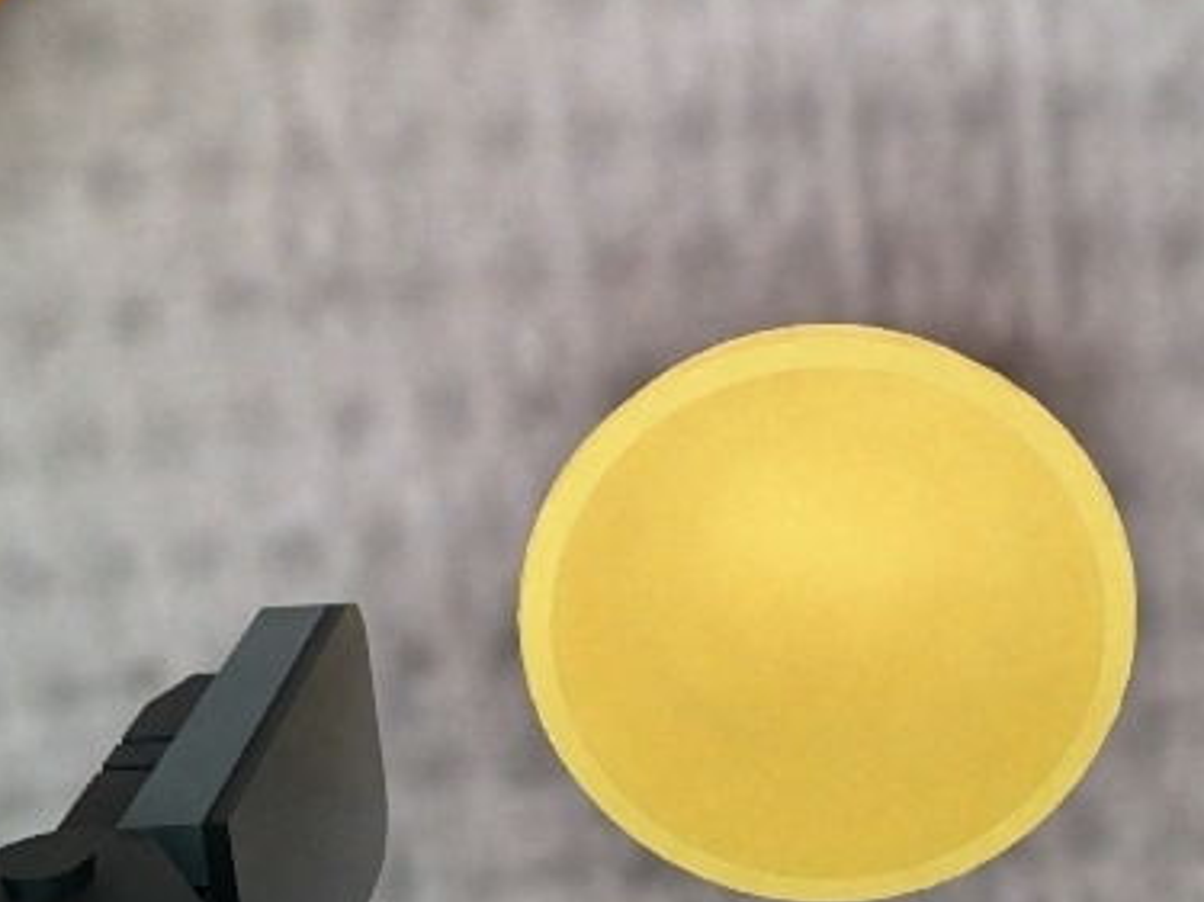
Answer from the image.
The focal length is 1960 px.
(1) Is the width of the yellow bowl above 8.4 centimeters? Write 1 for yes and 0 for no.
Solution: 0
